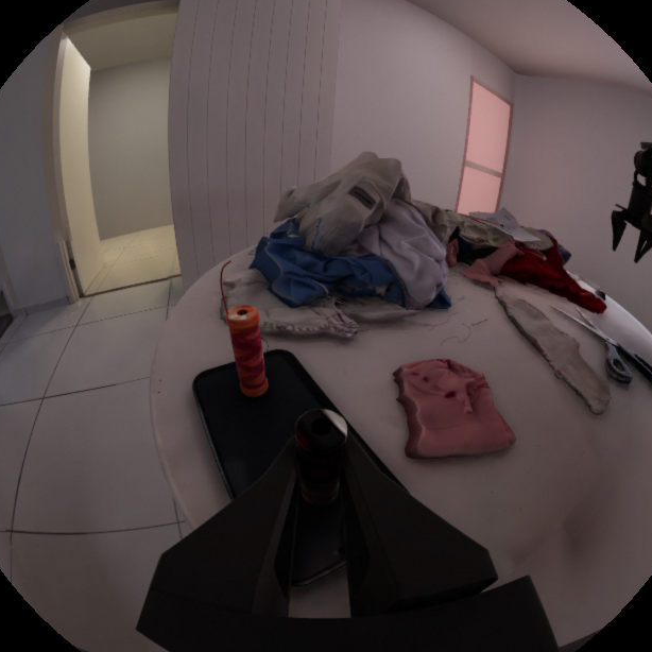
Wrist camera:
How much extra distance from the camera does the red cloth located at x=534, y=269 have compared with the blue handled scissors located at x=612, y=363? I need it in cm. About 19.7cm
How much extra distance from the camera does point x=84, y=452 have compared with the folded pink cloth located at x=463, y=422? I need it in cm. About 50.8cm
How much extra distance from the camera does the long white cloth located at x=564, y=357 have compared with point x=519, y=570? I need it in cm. About 15.6cm
